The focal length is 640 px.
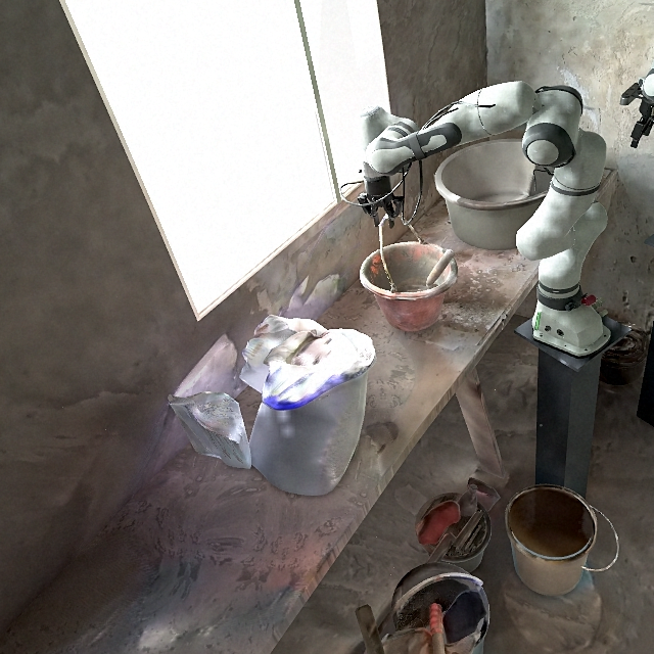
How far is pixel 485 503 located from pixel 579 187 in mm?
1372

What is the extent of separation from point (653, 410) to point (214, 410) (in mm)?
1856

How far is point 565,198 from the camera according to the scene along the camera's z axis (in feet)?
5.119

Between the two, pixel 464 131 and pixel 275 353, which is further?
pixel 275 353

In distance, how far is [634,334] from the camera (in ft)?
9.410

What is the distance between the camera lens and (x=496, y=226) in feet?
7.200

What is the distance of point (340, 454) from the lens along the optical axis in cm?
166.1

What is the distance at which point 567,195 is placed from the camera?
1.550 metres

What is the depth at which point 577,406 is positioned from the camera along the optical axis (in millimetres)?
2030

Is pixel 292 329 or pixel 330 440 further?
pixel 292 329

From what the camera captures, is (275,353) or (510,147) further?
(510,147)

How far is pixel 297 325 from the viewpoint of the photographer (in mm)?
1870

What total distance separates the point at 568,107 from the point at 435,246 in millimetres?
687

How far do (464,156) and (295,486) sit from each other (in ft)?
4.714

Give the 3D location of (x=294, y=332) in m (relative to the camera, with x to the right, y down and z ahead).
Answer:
(-0.093, 0.016, 1.862)

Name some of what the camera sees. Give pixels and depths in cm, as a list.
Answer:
- reddish mixing bucket [403, 289]: 215.5 cm
- beige pail [555, 560]: 202.4 cm
- crumpled sack [202, 420]: 164.8 cm
- open sack [297, 414]: 166.2 cm

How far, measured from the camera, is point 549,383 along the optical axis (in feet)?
6.665

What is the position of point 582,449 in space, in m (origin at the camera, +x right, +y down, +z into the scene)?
(0.884, 0.421, 2.214)
